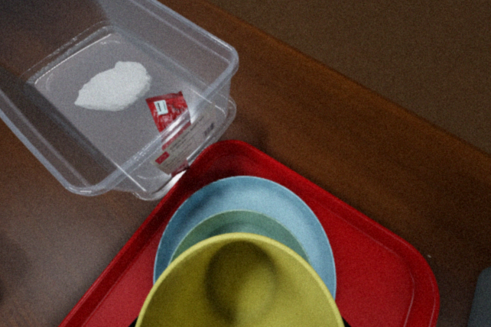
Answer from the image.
> fingertips—the clear plastic bin at (47, 0) distance (cm)? A rough figure will do. Leave out the unit.
43
